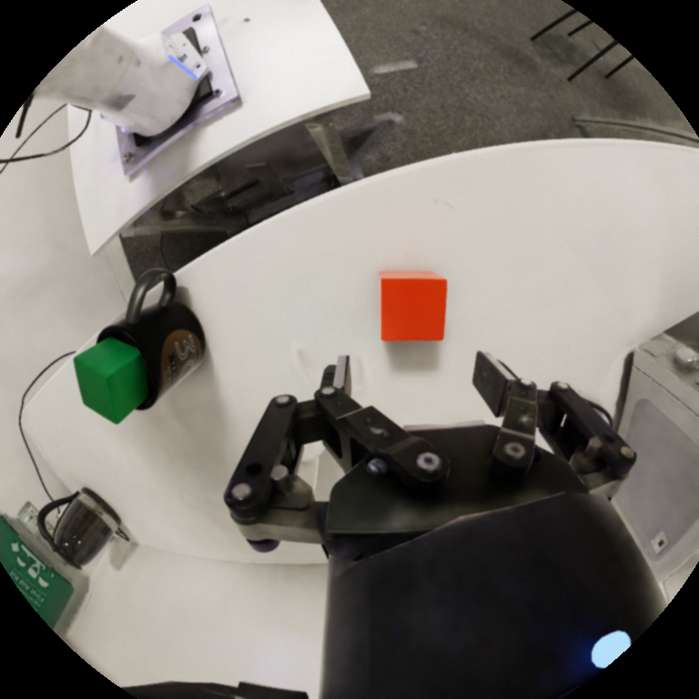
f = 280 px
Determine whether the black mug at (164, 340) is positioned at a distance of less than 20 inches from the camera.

Yes.

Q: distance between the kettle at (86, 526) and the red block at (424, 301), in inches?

About 37.4 inches.

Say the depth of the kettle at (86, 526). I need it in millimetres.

About 409 millimetres.

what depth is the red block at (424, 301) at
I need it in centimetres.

About 20.2 centimetres.

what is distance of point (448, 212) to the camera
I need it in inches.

About 8.6 inches.

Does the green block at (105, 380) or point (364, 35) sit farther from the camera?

Point (364, 35).

